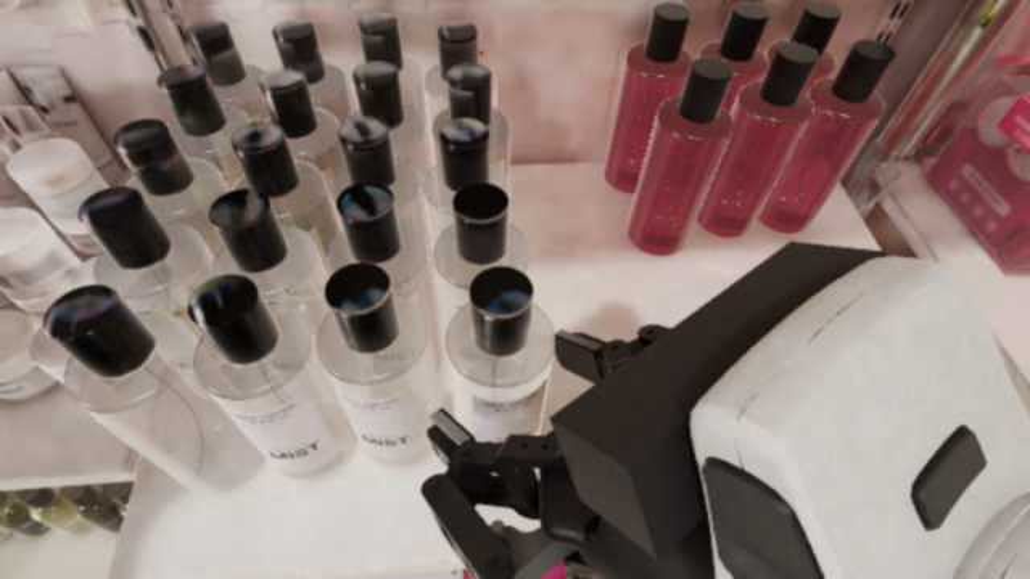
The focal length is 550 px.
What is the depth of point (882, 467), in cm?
9.3
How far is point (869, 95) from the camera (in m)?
0.392
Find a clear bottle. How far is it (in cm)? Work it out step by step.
Pixel: (387, 417)
Edges: (339, 400), (435, 371)
Span in pixels = sqrt((435 - 339)^2 + (400 - 371)^2) = 100 px
Actual span ≈ 5.0 cm
Depth = focal length * actual span / span in pixels = 550 * 5.0 / 100 = 27.5 cm
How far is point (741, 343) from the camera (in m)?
0.122
